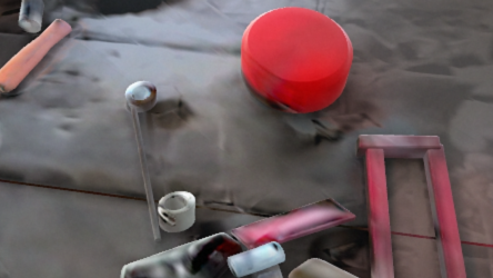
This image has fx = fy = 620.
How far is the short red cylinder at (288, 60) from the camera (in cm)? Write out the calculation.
True span ≈ 9.3 cm
Edges: (240, 60), (351, 60)
Apparent span = 351 - 240 = 111 px
Depth = focal length * true span / apparent span = 620 * 9.3 / 111 = 51.9 cm
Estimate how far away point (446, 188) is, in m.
0.484
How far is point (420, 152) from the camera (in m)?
0.507
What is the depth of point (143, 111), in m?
0.549
